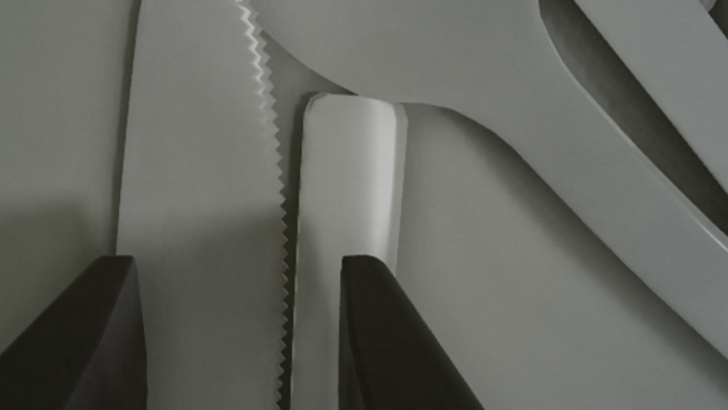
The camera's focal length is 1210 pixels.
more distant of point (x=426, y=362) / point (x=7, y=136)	point (x=7, y=136)
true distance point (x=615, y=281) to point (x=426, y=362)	47 mm
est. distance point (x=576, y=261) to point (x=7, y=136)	56 mm
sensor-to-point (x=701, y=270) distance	103 mm
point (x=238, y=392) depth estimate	115 mm
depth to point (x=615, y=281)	118 mm
